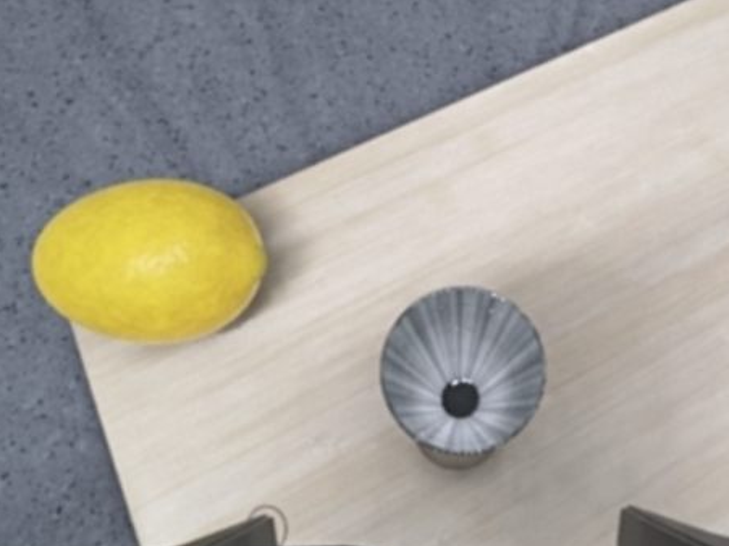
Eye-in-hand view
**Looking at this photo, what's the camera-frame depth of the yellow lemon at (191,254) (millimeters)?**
about 276 mm

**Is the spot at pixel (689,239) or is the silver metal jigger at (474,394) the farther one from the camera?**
the spot at pixel (689,239)

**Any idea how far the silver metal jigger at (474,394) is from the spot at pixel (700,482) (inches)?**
about 4.5 in

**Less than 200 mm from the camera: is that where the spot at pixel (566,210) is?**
no

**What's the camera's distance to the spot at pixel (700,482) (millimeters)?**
about 286 mm

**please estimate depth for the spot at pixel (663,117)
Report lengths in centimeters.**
about 33.9 cm

